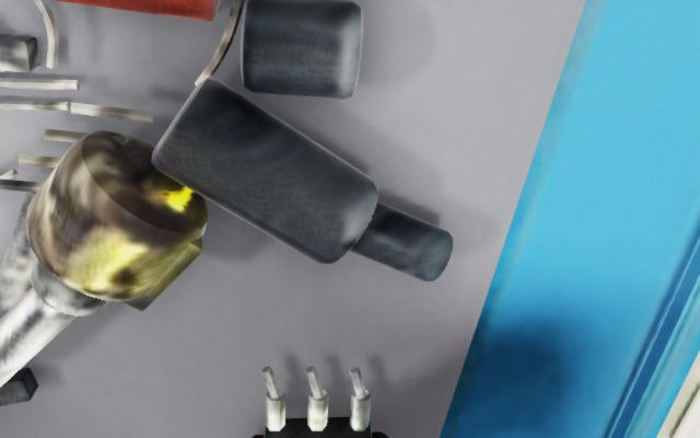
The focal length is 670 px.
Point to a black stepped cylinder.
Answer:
(234,138)

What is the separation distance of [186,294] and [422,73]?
0.146 feet

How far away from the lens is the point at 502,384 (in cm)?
10.8

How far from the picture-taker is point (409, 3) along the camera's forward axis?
0.259 ft

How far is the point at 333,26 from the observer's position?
0.228 feet

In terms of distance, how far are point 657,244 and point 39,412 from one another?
0.315 feet

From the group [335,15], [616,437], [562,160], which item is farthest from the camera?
[616,437]

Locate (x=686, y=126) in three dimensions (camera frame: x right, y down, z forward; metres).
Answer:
(0.045, -0.012, 0.090)

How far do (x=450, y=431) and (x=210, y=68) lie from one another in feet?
0.234

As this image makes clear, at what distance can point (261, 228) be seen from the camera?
7.8 centimetres

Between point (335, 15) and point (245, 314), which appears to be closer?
point (335, 15)

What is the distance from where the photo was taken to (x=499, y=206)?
0.091 metres

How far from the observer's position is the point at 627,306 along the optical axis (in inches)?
4.02

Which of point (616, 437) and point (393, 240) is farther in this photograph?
point (616, 437)

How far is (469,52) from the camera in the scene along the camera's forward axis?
3.21 inches

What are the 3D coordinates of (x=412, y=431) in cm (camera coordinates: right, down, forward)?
(1.0, 3.4, 10.8)

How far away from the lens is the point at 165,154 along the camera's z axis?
0.072 meters

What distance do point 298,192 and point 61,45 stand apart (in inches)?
1.33
